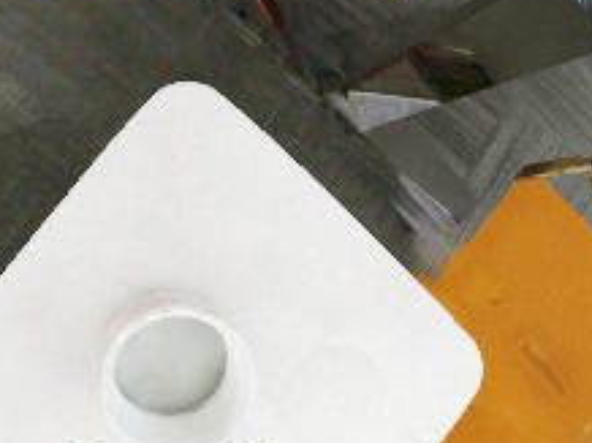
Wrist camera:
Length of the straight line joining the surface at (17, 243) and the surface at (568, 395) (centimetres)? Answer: About 120.3 centimeters.
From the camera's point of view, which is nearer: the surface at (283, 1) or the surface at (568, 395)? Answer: The surface at (283, 1).
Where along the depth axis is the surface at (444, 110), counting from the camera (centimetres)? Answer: About 121.9 centimeters.
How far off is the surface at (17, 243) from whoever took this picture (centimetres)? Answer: About 99.2 centimeters.
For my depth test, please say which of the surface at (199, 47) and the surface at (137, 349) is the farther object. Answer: The surface at (199, 47).
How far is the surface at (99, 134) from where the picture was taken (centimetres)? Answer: About 103.1 centimeters.
